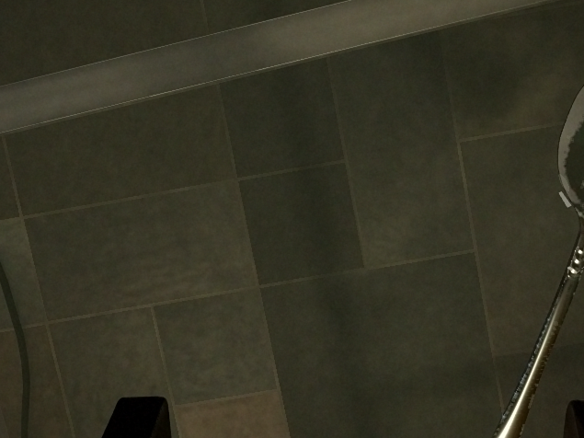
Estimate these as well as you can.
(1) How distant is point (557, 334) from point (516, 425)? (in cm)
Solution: ~3.6 centimeters
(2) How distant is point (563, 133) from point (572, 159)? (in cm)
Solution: ~1.2 centimeters
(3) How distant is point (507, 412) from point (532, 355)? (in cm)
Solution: ~2.3 centimeters
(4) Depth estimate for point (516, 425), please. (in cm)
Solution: ~25.6 centimeters
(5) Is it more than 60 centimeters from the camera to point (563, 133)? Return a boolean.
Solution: false
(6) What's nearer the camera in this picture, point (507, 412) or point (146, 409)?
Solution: point (146, 409)
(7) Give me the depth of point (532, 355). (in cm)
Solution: ~25.0 centimeters
